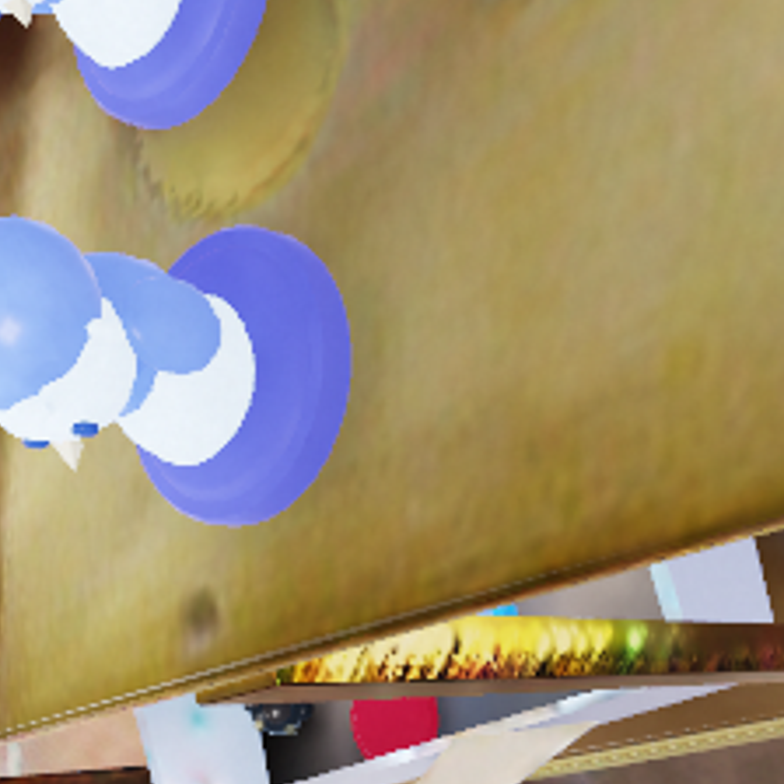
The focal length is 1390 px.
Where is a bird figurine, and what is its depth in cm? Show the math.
Pixel: (75, 355)
Endpoints: (31, 447), (127, 256)
Apparent size = √((127 - 31)² + (447 - 256)²) = 214 px
True size ≈ 3.0 cm
Distance = focal length · true size / apparent size = 1390 · 3.0 / 214 = 19.5 cm
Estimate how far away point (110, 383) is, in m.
0.19
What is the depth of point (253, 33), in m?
0.22
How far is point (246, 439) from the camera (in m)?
0.20
